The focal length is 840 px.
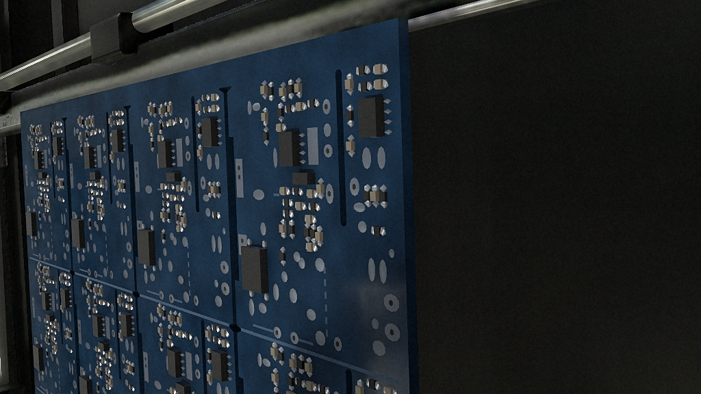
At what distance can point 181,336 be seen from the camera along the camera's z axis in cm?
16.8

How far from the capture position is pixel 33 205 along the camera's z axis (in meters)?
0.261

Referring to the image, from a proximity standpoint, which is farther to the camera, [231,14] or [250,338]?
[231,14]

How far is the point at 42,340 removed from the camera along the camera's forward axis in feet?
0.861

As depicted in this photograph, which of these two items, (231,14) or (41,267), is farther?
(41,267)

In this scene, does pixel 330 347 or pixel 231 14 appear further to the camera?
pixel 231 14

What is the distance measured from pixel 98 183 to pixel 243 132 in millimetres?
78

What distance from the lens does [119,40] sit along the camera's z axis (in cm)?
19.9

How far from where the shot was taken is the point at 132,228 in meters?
0.189

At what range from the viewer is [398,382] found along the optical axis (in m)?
0.109

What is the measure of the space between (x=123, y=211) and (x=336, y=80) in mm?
93

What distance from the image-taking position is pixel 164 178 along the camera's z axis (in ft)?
0.563

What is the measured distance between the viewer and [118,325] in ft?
0.663

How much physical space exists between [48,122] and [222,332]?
0.393 ft

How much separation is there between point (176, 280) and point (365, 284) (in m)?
0.066

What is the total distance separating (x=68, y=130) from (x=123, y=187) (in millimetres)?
45

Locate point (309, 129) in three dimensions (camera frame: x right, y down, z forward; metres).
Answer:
(-0.006, -0.010, 0.124)

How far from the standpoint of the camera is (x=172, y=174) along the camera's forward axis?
0.539 ft

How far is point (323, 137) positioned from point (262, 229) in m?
0.024

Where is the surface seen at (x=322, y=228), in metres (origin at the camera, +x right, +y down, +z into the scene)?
(-0.004, 0.005, 0.123)

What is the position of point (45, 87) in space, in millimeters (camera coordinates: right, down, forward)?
(-92, -33, 254)

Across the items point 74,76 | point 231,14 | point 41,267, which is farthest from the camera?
point 41,267

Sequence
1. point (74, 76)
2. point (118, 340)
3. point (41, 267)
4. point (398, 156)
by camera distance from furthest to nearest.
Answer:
point (41, 267)
point (74, 76)
point (118, 340)
point (398, 156)
